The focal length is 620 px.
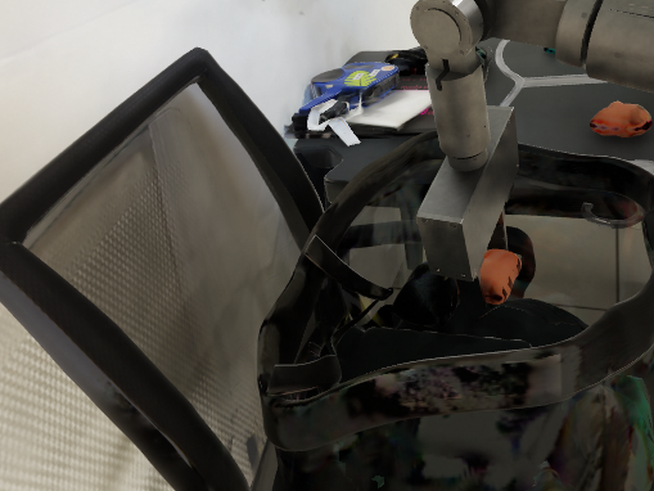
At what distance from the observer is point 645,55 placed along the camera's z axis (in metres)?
0.397

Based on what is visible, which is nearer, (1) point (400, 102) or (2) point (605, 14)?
(2) point (605, 14)

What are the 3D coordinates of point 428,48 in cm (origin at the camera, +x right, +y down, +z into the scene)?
(8.4, -16.2, 50.0)

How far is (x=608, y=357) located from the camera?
0.428m

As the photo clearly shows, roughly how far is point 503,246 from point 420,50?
0.663m

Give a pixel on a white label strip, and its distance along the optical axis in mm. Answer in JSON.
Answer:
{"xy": [342, 130], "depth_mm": 1023}

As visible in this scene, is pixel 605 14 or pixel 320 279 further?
pixel 320 279

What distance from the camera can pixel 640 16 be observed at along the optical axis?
1.294 feet

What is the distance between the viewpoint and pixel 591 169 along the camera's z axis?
2.256 feet

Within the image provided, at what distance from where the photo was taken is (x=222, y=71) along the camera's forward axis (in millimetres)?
733

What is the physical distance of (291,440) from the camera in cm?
50.2

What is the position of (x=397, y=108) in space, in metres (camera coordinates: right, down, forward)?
(0.123, -0.239, 1.063)

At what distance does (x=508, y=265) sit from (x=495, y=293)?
0.040m

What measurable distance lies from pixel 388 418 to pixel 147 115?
0.385 metres

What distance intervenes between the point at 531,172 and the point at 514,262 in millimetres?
112

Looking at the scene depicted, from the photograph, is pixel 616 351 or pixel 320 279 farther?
pixel 320 279

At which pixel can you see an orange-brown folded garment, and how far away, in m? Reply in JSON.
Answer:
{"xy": [640, 122], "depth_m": 0.855}

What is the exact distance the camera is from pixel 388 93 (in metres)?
1.128

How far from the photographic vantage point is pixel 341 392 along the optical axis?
1.536 ft
